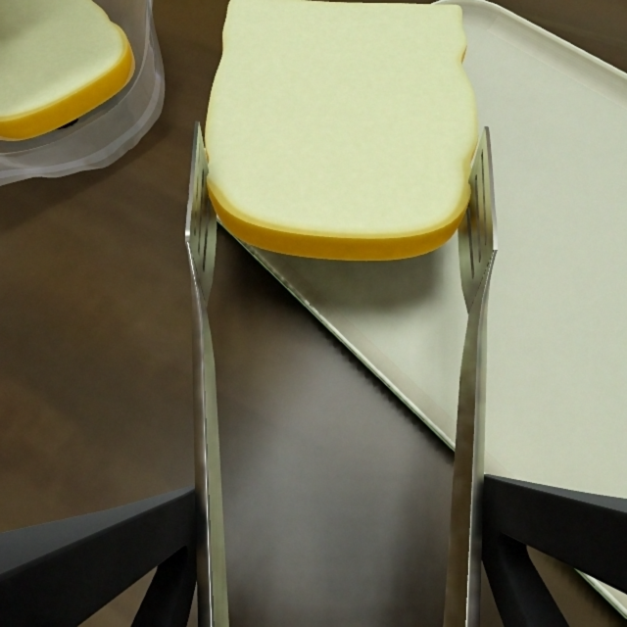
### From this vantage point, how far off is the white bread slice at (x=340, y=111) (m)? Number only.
0.199

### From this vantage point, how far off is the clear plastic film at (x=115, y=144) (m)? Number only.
0.264

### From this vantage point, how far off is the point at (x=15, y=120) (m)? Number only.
0.262

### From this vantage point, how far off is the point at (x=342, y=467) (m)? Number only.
0.190

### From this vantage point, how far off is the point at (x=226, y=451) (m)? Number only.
0.194

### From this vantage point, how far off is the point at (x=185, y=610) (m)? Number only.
0.098

